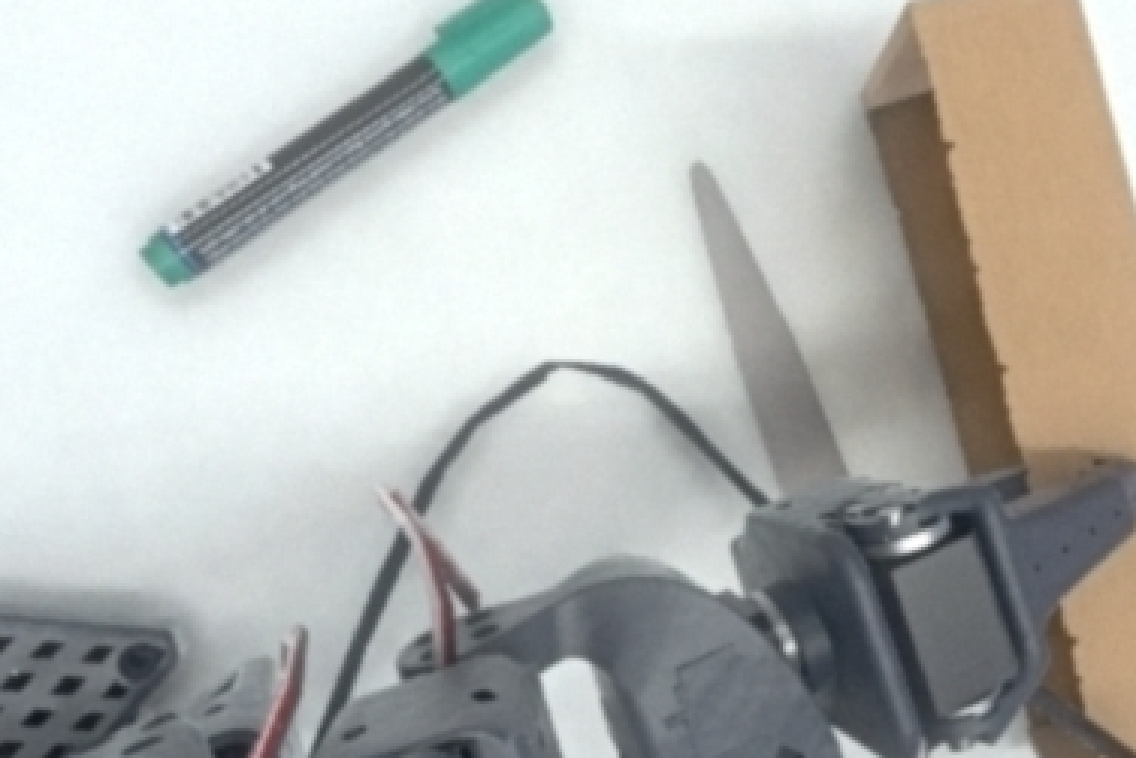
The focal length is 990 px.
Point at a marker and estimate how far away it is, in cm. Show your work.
Location: (237, 221)
Endpoints: (154, 269), (444, 76)
Span in the image = √((444 − 154)² + (269 − 76)²) = 348 px
Actual span ≈ 9.5 cm
Distance = focal length × actual span ÷ span in the image = 990 × 9.5 ÷ 348 = 27.0 cm
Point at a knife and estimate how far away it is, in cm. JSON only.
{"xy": [811, 457], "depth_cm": 34.3}
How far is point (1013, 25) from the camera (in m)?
0.248
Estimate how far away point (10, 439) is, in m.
0.260
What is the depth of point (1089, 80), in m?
0.249
